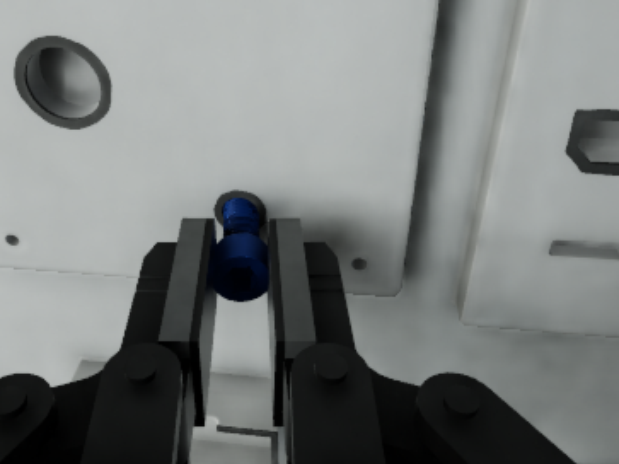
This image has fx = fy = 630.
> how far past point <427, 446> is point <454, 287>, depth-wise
7.5 centimeters.
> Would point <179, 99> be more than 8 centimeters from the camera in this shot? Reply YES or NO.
YES.
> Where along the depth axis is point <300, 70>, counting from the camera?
12.5 centimeters.
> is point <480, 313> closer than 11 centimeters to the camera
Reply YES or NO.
NO.
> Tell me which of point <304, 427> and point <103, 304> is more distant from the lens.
Point <103, 304>.
